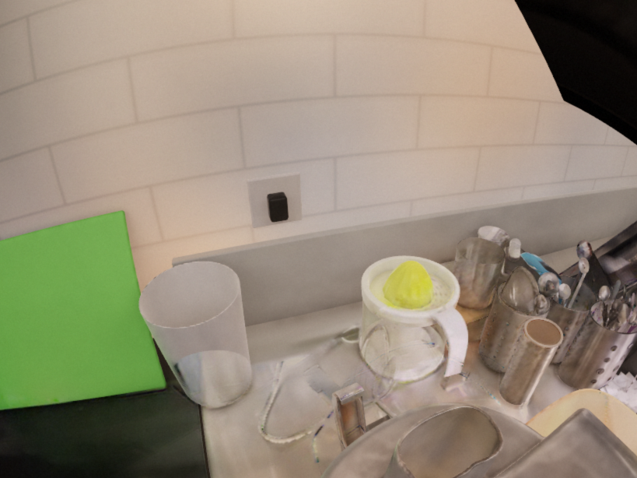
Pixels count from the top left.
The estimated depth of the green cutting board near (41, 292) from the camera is 51.1 centimeters.
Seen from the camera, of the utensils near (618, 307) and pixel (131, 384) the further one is pixel (131, 384).
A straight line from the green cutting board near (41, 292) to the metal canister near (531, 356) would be 77.0 centimeters long.
